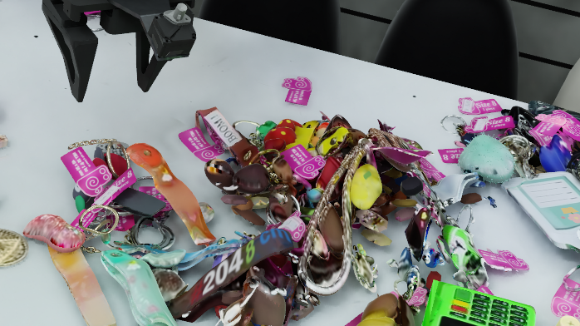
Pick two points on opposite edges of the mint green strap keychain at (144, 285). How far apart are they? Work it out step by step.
True span ≈ 2.6 cm
Edges: (127, 296), (156, 279)
Span in the image = √((156 − 127)² + (296 − 279)²) = 34 px
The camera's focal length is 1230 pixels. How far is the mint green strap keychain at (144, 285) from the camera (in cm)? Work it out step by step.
Distance = focal length × true span / span in the image = 1230 × 2.6 / 34 = 94.1 cm
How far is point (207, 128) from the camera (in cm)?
110.4
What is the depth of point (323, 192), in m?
0.998
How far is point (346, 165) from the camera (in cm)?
101.1
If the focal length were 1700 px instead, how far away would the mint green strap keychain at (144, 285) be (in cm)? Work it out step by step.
Distance = focal length × true span / span in the image = 1700 × 2.6 / 34 = 130.0 cm
